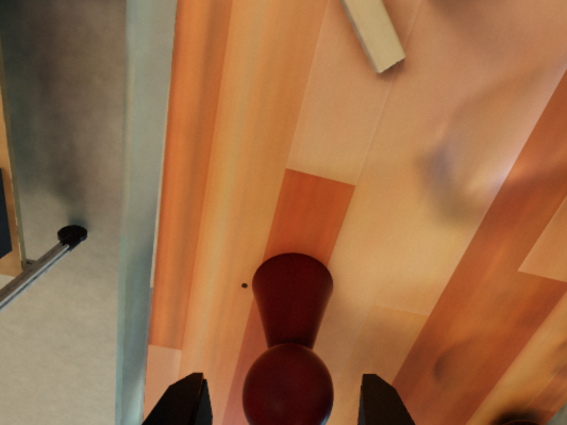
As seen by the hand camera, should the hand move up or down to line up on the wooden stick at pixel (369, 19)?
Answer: up
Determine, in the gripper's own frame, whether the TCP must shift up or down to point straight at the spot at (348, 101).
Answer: up
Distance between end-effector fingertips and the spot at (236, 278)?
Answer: 6.0 cm
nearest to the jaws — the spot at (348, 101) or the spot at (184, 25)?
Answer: the spot at (348, 101)
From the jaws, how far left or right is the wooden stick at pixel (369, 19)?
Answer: 2.8 cm right
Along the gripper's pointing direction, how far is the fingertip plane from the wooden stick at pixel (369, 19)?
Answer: 4.3 cm
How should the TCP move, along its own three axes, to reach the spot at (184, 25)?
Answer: 3.4 cm left, 11.4 cm up and 5.3 cm forward
